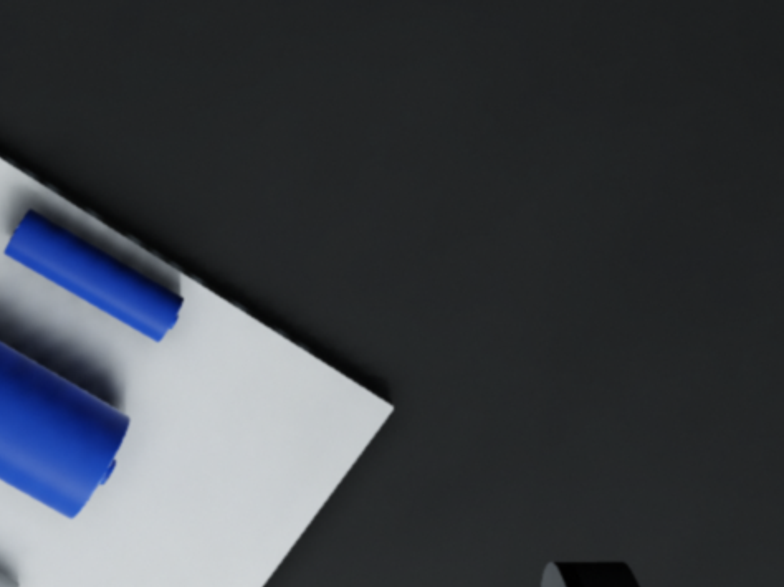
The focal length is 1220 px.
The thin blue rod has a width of 15 mm.
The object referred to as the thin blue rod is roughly 50 mm long.
